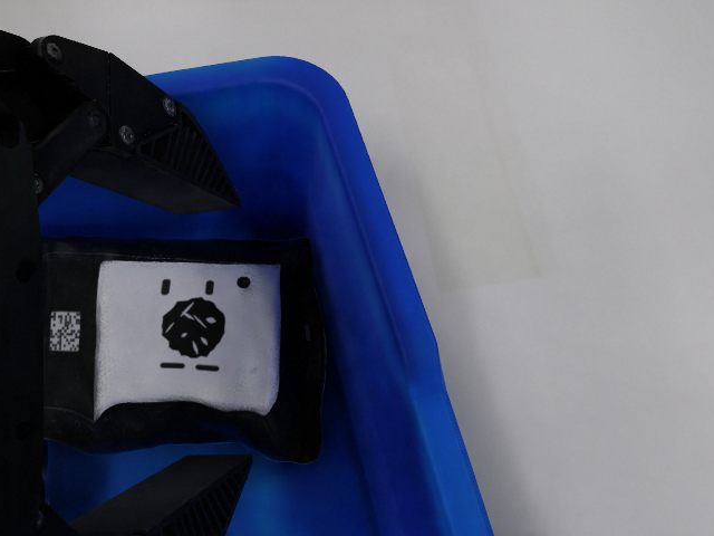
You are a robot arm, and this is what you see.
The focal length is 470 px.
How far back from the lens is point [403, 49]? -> Approximately 273 mm
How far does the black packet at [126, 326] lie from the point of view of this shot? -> Approximately 173 mm
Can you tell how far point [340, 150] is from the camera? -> Approximately 153 mm
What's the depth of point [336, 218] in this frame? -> Approximately 166 mm
